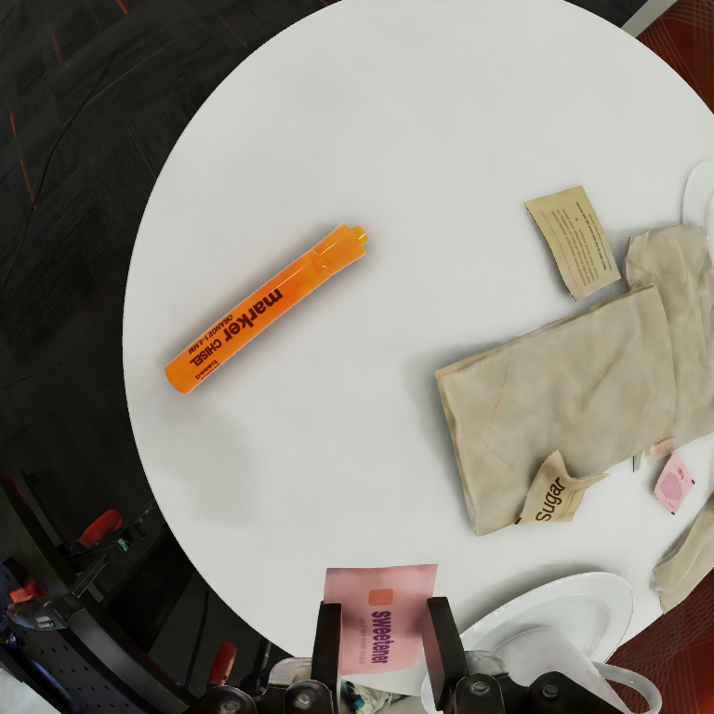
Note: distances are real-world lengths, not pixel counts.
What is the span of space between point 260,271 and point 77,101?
4.700 ft

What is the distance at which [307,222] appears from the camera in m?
0.18

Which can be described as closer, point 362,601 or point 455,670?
point 455,670

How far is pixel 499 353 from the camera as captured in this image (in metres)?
0.18

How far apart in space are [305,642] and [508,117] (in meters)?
0.37

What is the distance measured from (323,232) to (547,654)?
305mm

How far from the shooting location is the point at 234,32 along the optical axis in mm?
848

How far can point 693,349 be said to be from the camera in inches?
7.52

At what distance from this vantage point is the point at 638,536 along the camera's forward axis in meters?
0.21

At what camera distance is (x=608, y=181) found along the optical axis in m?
0.19

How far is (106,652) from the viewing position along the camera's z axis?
0.609 ft

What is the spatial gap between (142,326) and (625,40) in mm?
437

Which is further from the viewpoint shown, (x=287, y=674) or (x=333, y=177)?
(x=333, y=177)

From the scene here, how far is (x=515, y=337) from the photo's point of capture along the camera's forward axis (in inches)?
7.52

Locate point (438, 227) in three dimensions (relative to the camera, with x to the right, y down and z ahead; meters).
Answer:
(0.043, -0.068, 0.185)

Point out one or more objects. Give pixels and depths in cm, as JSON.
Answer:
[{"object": "pink packet", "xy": [388, 603], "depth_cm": 10.5}, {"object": "orange marker", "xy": [213, 353], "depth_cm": 16.7}, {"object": "beige napkin", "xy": [619, 370], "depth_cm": 18.7}, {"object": "brown sugar packet", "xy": [555, 484], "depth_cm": 18.7}]

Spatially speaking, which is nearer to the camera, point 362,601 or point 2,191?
point 362,601

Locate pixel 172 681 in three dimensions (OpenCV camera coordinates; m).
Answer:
(-0.157, 0.276, 0.202)
